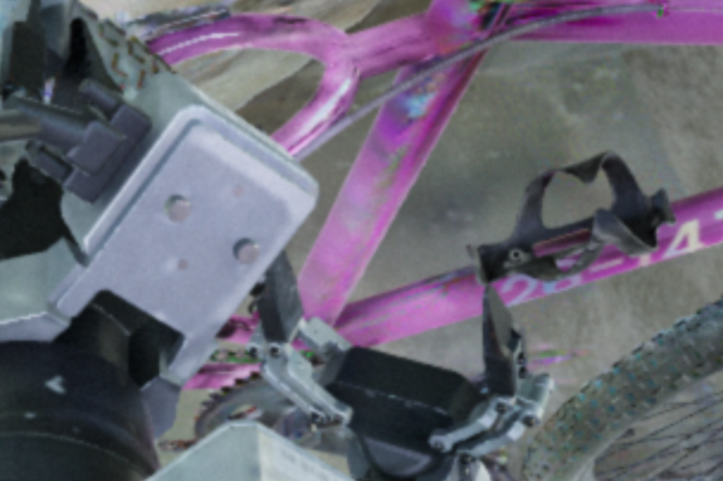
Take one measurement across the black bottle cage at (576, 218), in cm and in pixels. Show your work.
True size ≈ 14.0 cm
Opposite edges: (468, 253), (665, 190)
Size in the image = √((665 - 468)² + (253 - 190)²) = 207 px
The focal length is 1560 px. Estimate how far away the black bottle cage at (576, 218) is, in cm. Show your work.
Depth = focal length × true size / size in the image = 1560 × 14.0 / 207 = 105.5 cm
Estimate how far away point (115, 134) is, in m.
0.329
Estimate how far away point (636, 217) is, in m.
1.075
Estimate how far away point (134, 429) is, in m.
0.329
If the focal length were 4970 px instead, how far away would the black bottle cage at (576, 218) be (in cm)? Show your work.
Depth = focal length × true size / size in the image = 4970 × 14.0 / 207 = 336.1 cm
